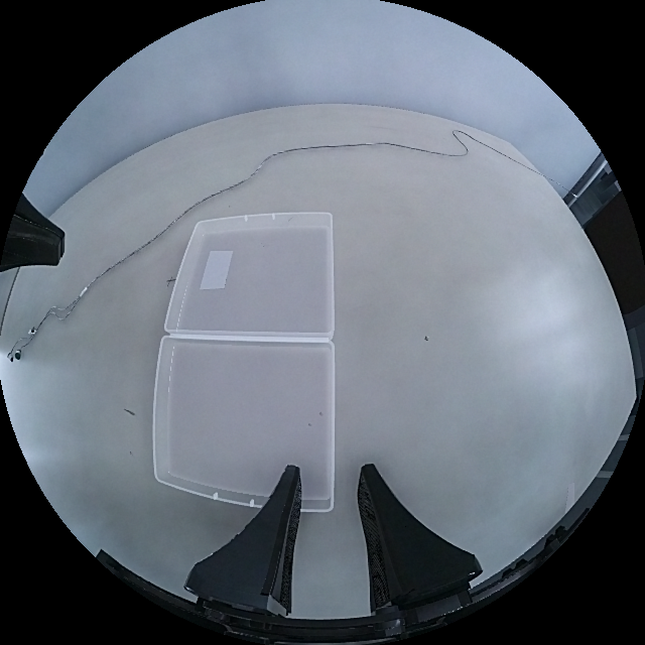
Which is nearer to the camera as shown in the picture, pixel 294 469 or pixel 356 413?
pixel 294 469

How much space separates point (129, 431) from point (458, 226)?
323 millimetres

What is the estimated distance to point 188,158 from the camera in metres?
0.216

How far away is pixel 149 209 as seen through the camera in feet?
0.593

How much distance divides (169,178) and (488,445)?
0.419m

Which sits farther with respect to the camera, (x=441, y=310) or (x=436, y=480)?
(x=441, y=310)

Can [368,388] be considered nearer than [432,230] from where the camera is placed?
Yes

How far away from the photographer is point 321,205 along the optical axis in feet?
0.566

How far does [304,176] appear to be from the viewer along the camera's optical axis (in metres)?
0.187

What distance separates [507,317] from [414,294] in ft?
0.293

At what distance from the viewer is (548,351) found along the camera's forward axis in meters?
0.131

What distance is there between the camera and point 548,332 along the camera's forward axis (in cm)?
13.7

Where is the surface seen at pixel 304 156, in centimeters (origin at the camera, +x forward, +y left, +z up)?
(20.2, 2.0, 18.3)

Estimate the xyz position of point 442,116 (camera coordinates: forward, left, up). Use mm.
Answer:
(298, -267, 458)

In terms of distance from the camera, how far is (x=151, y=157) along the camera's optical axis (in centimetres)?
23.5

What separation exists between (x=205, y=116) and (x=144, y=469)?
0.525m

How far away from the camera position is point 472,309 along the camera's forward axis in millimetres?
142

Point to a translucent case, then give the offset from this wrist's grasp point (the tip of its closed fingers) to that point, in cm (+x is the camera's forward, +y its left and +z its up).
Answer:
(215,430), offset (2.0, 6.7, 1.4)
